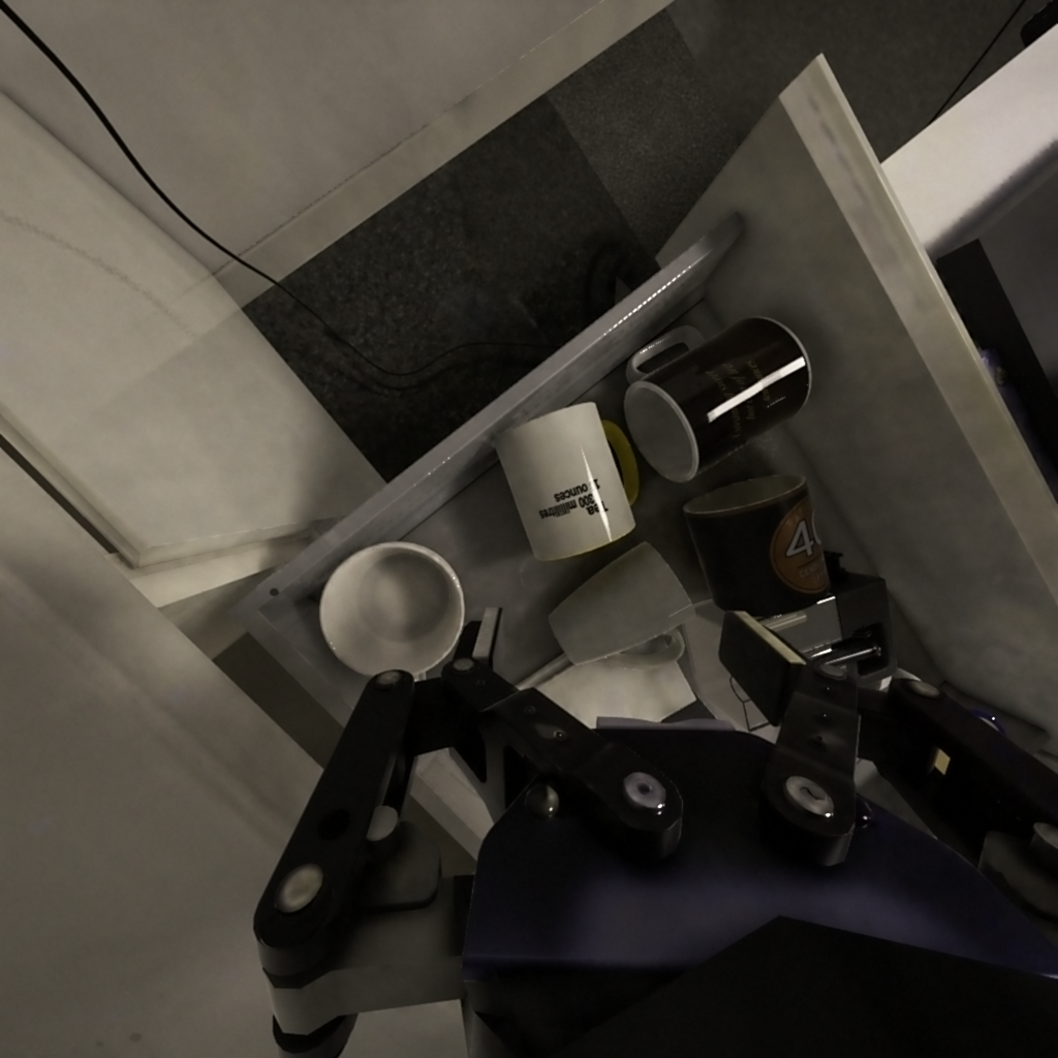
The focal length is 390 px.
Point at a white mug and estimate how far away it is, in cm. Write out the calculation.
Pixel: (565, 490)
Endpoints: (550, 413), (599, 546)
Size in pixels = √((599 - 550)² + (546 - 413)²) = 142 px
Physical size ≈ 9.5 cm
Depth = focal length · physical size / size in pixels = 390 · 9.5 / 142 = 26.1 cm
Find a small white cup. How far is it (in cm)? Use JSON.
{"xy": [384, 585], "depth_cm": 31.9}
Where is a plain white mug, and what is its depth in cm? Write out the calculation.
Pixel: (617, 604)
Endpoints: (570, 660), (681, 586)
Size in pixels = √((681 - 570)² + (660 - 586)²) = 133 px
Physical size ≈ 10.3 cm
Depth = focal length · physical size / size in pixels = 390 · 10.3 / 133 = 30.2 cm
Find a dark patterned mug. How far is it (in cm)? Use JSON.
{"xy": [761, 558], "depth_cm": 28.3}
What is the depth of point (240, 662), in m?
0.594
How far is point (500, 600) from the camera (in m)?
0.341
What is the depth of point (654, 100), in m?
1.008
